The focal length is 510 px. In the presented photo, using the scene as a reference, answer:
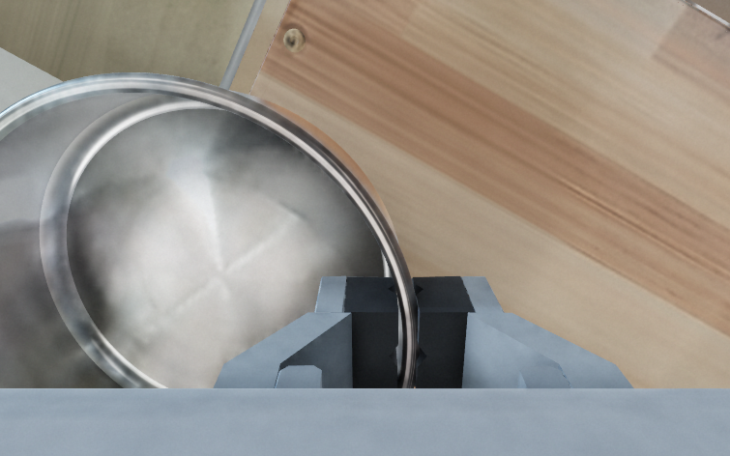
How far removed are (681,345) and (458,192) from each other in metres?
0.097

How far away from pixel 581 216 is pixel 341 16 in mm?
100

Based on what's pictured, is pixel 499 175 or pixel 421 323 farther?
pixel 499 175

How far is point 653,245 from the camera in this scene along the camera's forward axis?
0.169 metres

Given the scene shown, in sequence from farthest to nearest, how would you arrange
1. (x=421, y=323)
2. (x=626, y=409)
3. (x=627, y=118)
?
(x=627, y=118) > (x=421, y=323) > (x=626, y=409)

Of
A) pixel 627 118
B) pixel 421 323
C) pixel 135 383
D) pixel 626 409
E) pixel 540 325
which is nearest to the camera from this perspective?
pixel 626 409

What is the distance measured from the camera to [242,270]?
0.122 meters

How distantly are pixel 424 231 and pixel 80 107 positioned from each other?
0.368ft

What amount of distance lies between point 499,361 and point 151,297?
3.45 inches

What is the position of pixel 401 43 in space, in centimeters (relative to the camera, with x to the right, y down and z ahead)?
(1.1, -5.7, 15.6)

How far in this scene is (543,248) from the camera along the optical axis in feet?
0.568

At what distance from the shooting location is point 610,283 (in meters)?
0.175

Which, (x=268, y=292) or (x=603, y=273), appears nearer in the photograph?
(x=268, y=292)

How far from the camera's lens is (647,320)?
0.178m

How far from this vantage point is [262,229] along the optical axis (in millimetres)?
117

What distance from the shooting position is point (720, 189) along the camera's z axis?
16.1cm

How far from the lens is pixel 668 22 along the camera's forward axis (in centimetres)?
14.7

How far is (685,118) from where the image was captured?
0.155 metres

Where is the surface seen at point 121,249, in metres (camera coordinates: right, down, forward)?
(-0.059, 0.005, 0.123)

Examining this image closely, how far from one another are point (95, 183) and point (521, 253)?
5.14 inches

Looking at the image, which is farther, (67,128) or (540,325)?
(540,325)

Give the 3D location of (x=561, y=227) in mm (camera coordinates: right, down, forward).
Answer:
(66, 0, 170)

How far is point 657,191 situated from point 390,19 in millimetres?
101
